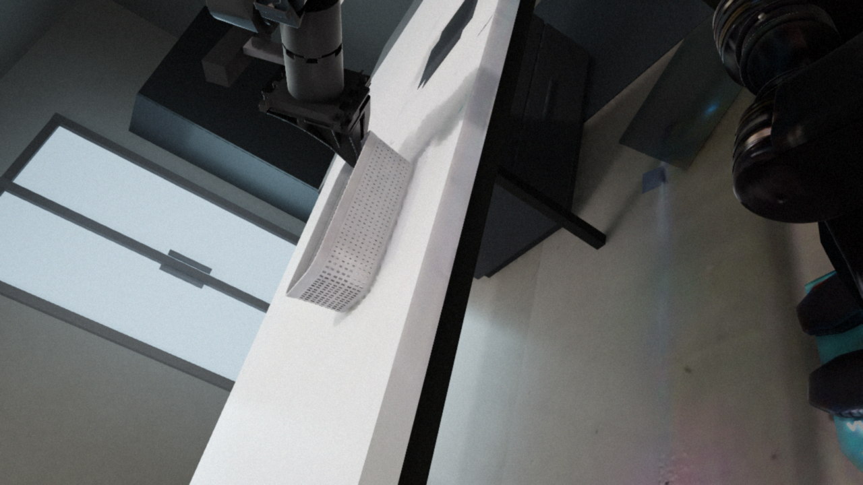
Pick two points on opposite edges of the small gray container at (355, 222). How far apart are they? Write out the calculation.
Physical size ≈ 18.0 cm
Edge pixels: (320, 306), (391, 148)
Apparent size = √((391 − 320)² + (306 − 148)²) = 173 px
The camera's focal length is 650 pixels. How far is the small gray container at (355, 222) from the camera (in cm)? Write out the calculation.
Depth = focal length × physical size ÷ apparent size = 650 × 18.0 ÷ 173 = 67.6 cm
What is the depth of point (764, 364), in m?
1.125
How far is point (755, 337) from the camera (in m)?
1.171
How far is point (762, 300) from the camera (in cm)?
119.7
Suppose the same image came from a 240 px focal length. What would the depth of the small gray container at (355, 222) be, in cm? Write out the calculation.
Depth = focal length × physical size ÷ apparent size = 240 × 18.0 ÷ 173 = 25.0 cm
